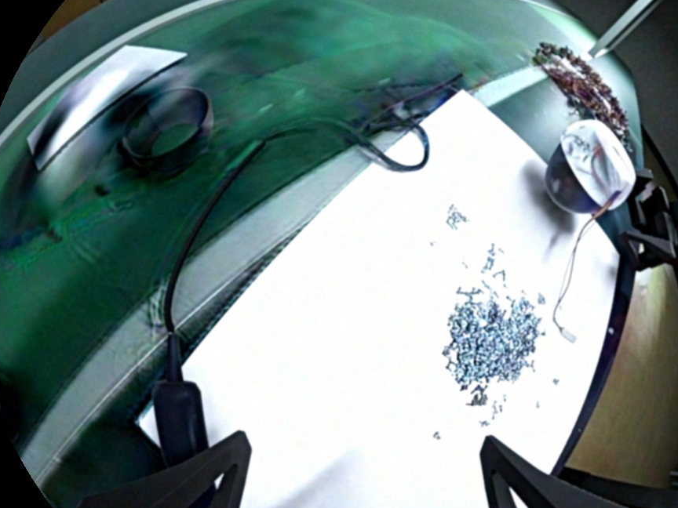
Question: The gripper should point straight at the black round ring located at x=186, y=101. How far must it move in each in-plane direction?
Answer: 0.181 m left and 0.200 m up

Question: The gripper should point straight at the black corded electric screwdriver located at x=188, y=442. How far must it move in each in-plane direction?
Answer: 0.105 m left and 0.033 m down

Question: The gripper should point straight at the rounded shell located at x=597, y=178. How far must it move in each in-plane direction?
Answer: 0.226 m right and 0.126 m up

Question: The gripper should point straight at point x=151, y=154. How far must it move in each in-plane direction?
Answer: 0.209 m left and 0.148 m up

Question: The gripper should point straight at point x=523, y=507. How far must it move in each in-plane direction?
Answer: 0.153 m right and 0.189 m down

Question: What advance is still needed to bring the fingertips level with the black round ring located at x=186, y=101?
Answer: approximately 0.158 m

Question: The gripper must shift which way to line up with point x=516, y=415, left or right?
Answer: right

Question: Let me know the depth of the rounded shell located at x=597, y=178.
Answer: approximately 0.212 m

